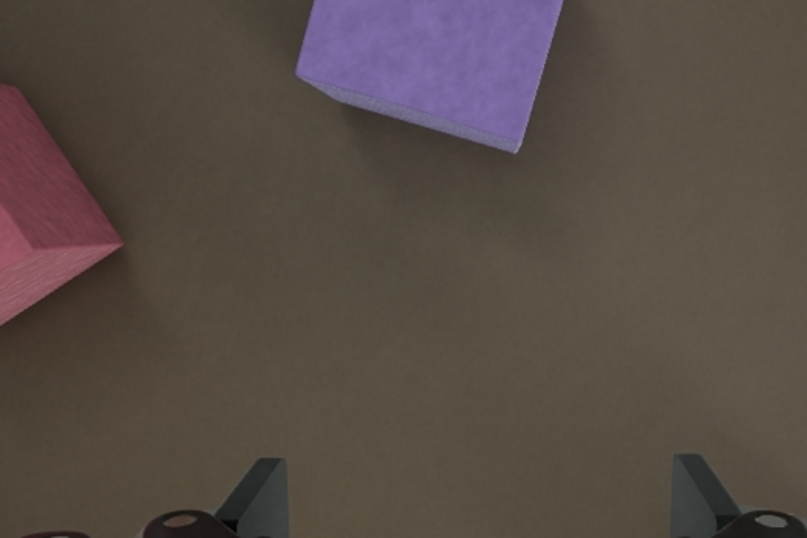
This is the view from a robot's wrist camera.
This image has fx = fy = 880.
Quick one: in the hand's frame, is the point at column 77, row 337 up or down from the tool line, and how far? Up 13 millimeters.
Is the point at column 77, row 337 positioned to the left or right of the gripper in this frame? Left.
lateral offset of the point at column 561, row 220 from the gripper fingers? Right 26 millimeters.
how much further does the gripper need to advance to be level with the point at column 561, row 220 98 millimeters.
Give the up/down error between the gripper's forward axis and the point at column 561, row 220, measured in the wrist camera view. Up 53 millimeters.
